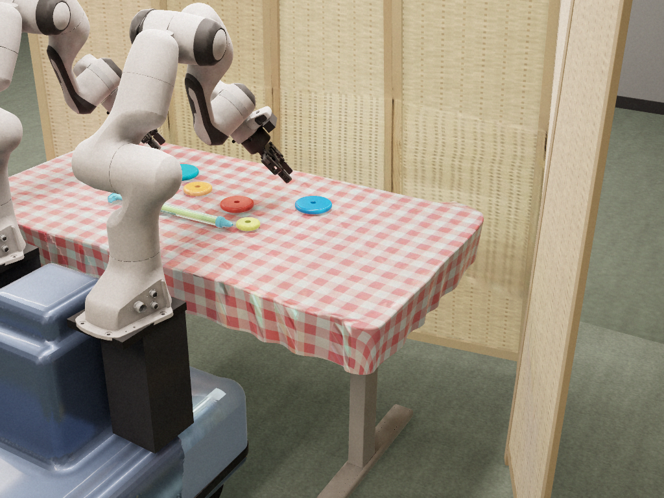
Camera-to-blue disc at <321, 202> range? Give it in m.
2.48m

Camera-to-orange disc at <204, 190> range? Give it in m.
2.55m

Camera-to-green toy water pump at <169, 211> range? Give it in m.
2.41m

